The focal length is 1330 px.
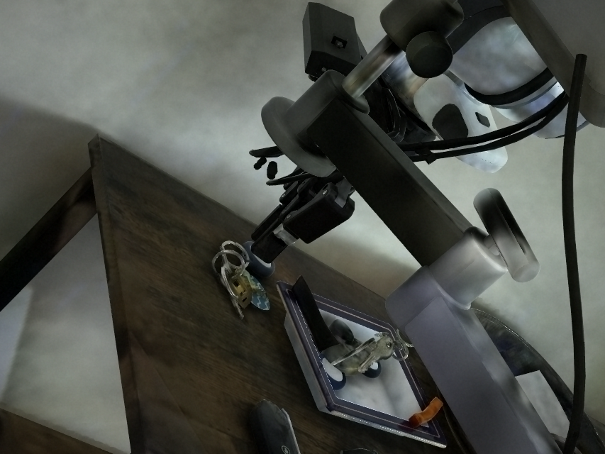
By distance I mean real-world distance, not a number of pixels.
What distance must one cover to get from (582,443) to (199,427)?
58.5 centimetres

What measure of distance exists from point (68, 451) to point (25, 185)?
13.30 inches

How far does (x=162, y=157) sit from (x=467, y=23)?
1.372 ft

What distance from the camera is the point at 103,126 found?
1168mm

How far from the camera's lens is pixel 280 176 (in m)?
1.25

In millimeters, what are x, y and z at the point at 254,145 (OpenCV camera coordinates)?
(-44, -75, 1217)

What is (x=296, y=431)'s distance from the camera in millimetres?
1064

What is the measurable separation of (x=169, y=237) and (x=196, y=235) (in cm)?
4.2

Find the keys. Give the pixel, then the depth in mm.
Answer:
[242, 281], 1148 mm

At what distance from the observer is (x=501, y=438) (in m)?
0.46

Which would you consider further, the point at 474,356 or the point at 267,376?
the point at 267,376

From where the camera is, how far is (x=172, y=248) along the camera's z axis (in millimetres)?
1117

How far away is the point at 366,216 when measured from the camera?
1.31 meters

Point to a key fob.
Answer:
(280,432)

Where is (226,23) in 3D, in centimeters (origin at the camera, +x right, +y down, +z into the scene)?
(-6.4, -17.2, 112.3)

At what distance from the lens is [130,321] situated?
3.265ft

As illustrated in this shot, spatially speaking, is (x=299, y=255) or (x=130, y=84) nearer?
(x=130, y=84)

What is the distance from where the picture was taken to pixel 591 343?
4.958 ft

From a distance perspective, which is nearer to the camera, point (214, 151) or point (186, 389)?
point (186, 389)
